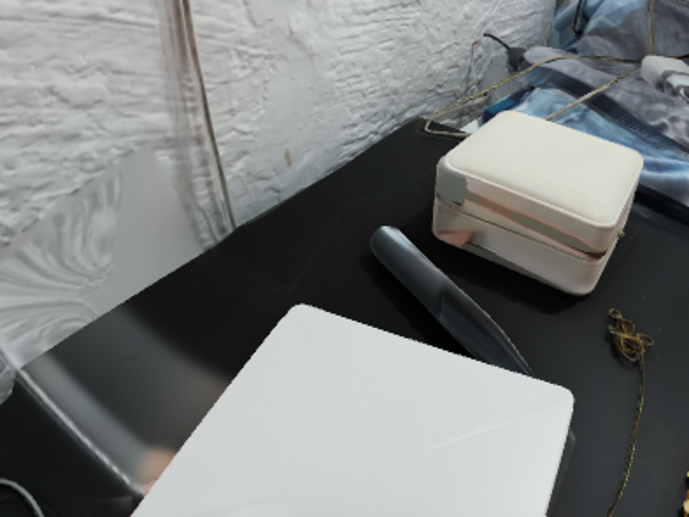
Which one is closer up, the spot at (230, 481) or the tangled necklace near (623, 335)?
spot at (230, 481)
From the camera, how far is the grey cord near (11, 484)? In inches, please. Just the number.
6.9
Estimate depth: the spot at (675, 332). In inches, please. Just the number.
8.9
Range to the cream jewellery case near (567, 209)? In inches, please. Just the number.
9.0
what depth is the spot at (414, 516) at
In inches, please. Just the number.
5.3
